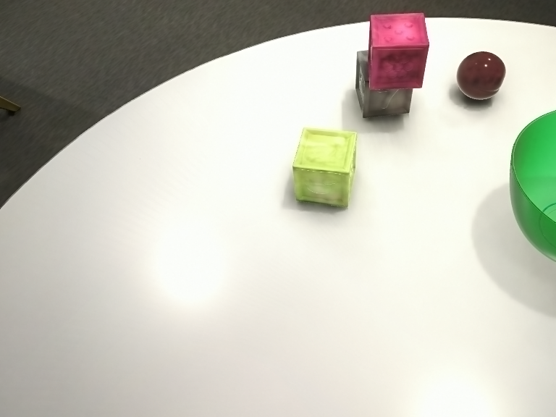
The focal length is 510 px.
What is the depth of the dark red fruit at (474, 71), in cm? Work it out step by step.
True size ≈ 5.0 cm
Endpoints: (459, 64), (501, 85)
Size in pixels = √((501 - 459)² + (85 - 64)²) = 47 px
Depth = focal length × true size / size in pixels = 510 × 5.0 / 47 = 54.3 cm
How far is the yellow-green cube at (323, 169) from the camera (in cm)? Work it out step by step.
True size ≈ 7.4 cm
Endpoints: (319, 203), (328, 129)
Size in pixels = √((328 - 319)² + (203 - 129)²) = 75 px
Depth = focal length × true size / size in pixels = 510 × 7.4 / 75 = 50.3 cm
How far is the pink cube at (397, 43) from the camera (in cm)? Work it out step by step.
True size ≈ 7.5 cm
Endpoints: (397, 13), (399, 88)
Size in pixels = √((399 - 397)² + (88 - 13)²) = 75 px
Depth = focal length × true size / size in pixels = 510 × 7.5 / 75 = 51.0 cm
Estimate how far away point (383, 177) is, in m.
0.53
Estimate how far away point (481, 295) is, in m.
0.44
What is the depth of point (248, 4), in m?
2.09
